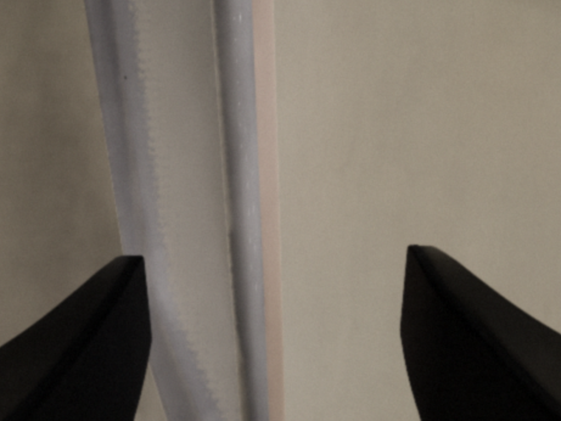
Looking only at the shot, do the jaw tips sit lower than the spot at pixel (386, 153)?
Yep.
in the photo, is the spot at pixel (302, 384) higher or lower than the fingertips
Lower.
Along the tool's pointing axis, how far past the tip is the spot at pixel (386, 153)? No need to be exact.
24 cm.
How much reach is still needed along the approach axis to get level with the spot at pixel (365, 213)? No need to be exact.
22 cm.
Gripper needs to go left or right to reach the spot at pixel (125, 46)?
Left.
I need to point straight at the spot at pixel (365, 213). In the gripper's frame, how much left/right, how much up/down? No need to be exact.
6 cm right, 9 cm down.
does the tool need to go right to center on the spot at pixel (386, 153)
Yep.
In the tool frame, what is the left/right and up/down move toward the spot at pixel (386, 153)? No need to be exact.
7 cm right, 6 cm down.
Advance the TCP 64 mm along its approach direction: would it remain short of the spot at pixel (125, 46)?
Yep.
